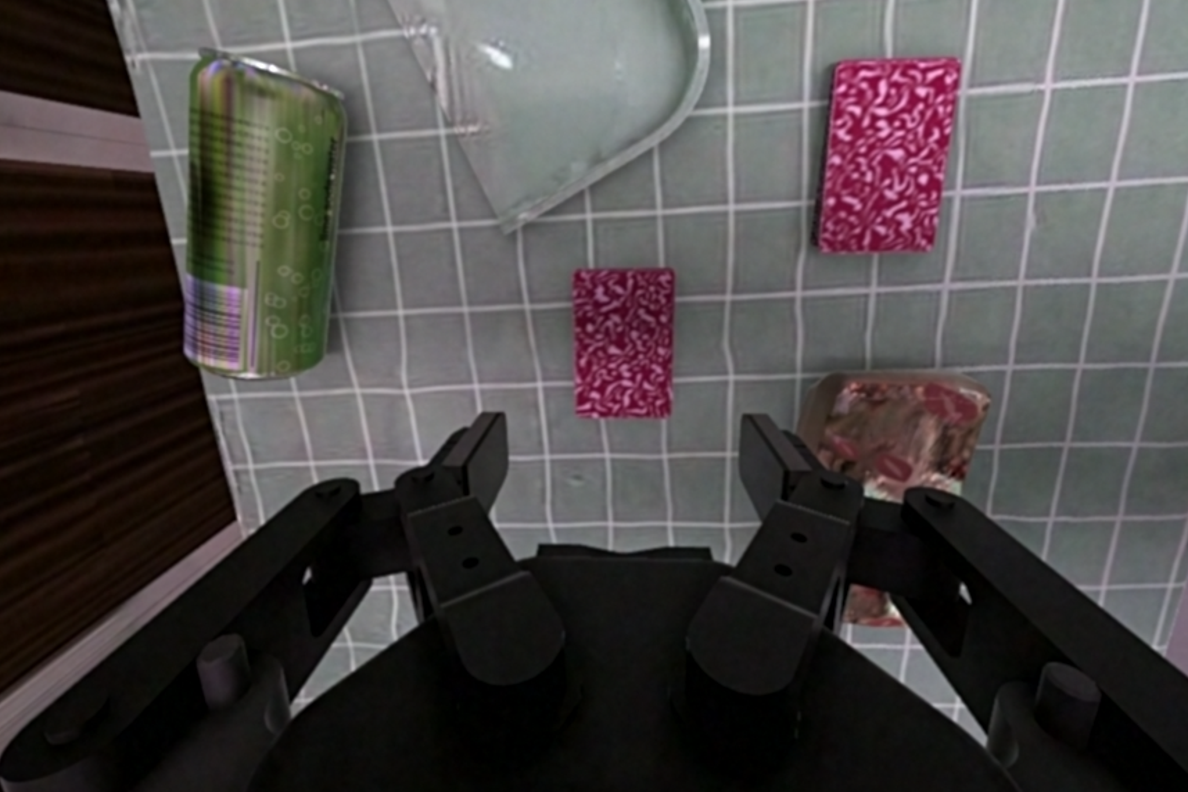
- the light green dustpan at pixel column 557, row 25 depth estimate: 23.2 centimeters
- approx. length of the green drink can at pixel column 268, row 128: 14.2 centimeters
